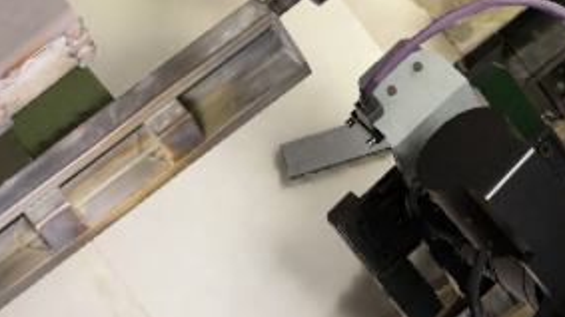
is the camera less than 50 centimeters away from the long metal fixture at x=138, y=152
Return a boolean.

False

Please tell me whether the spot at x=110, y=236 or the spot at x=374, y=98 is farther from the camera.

The spot at x=110, y=236.

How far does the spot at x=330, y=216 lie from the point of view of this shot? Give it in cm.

115.3 centimeters.

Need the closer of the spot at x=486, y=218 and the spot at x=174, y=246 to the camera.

The spot at x=486, y=218.

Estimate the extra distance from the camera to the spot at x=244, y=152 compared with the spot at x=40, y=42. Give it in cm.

18.3 centimeters.

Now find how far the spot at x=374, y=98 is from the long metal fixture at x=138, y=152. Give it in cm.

15.3 centimeters.

